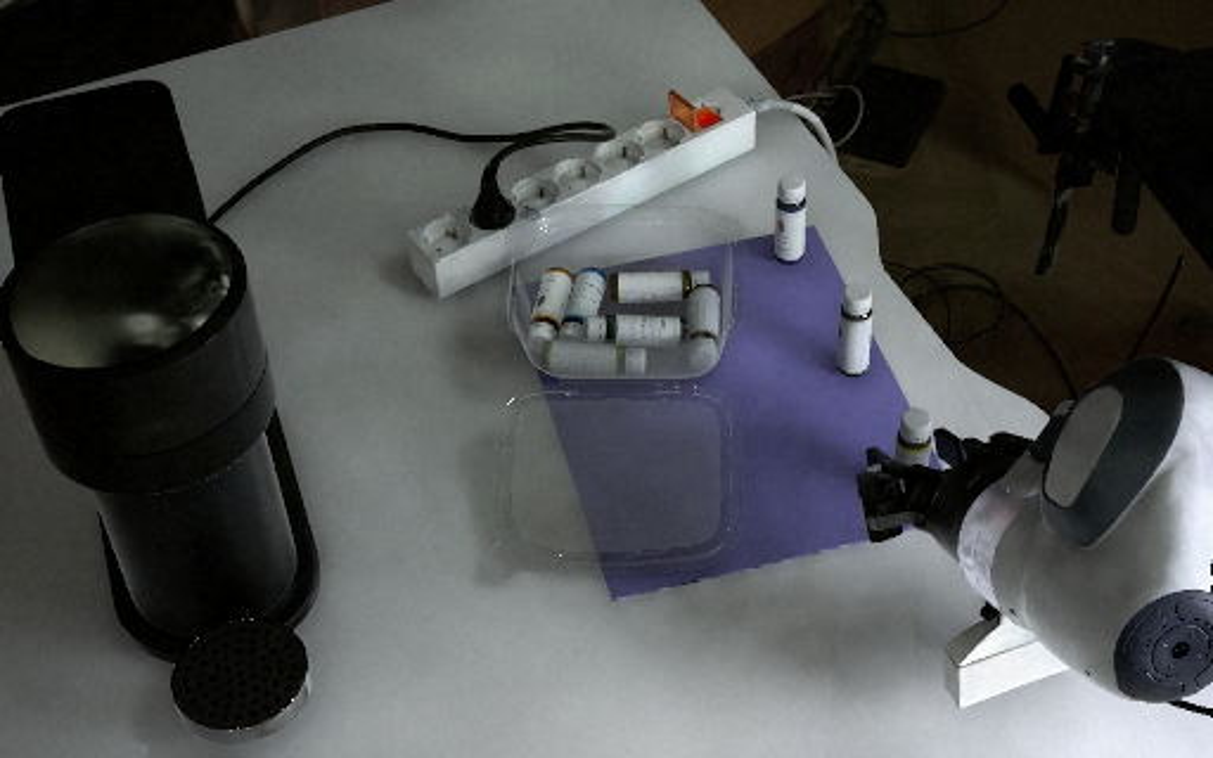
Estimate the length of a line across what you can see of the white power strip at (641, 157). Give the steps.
Physical size ≈ 6.0 cm
Endpoints: (628, 130), (660, 194)
Size in the image = √((660 − 628)² + (194 − 130)²) = 72 px
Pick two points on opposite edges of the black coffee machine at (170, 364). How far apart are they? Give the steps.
Physical size ≈ 13.9 cm
Endpoints: (24, 402), (264, 341)
Size in the image = √((264 − 24)² + (402 − 341)²) = 248 px
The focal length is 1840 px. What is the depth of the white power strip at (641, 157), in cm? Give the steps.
Depth = focal length × physical size / size in the image = 1840 × 6.0 / 72 = 153.3 cm
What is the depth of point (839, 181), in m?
1.556
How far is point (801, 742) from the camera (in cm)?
116.7
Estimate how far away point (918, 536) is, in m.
1.281
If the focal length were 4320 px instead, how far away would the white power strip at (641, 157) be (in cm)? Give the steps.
Depth = focal length × physical size / size in the image = 4320 × 6.0 / 72 = 360.0 cm
